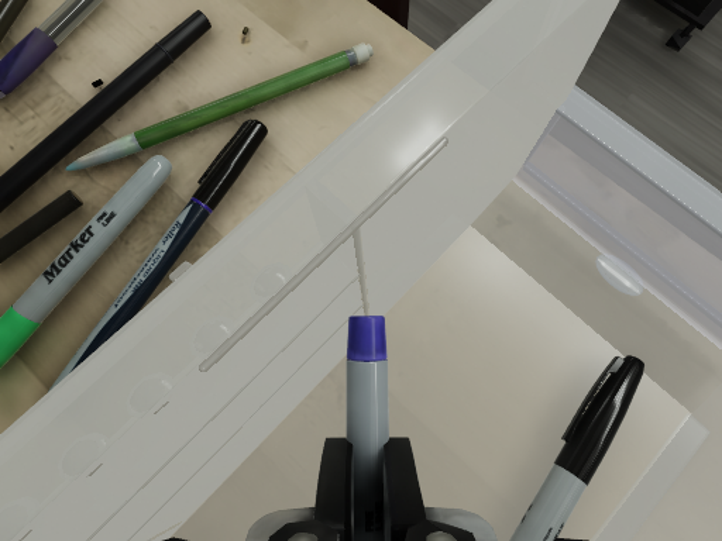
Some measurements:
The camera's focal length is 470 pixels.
**How far vertically does the long black pen at (14,178) sit from the gripper's forward line, in the gripper's own frame? Measure in cm. Tell me briefly.**
It's 8.4 cm up.

**Tell me how much farther the gripper must advance to line up with the purple writing instrument at (65,17). Measure in cm. Tell me briefly.**
Close to 12.2 cm.

**What lateral correction lines the TCP up with the long black pen at (14,178)? Measure in cm. Tell me briefly.**
For the long black pen at (14,178): 15.1 cm to the left.

**How far must you still advance to be level with the long black pen at (14,178)? Measure in cm. Tell me briefly.**
Something like 9.2 cm.

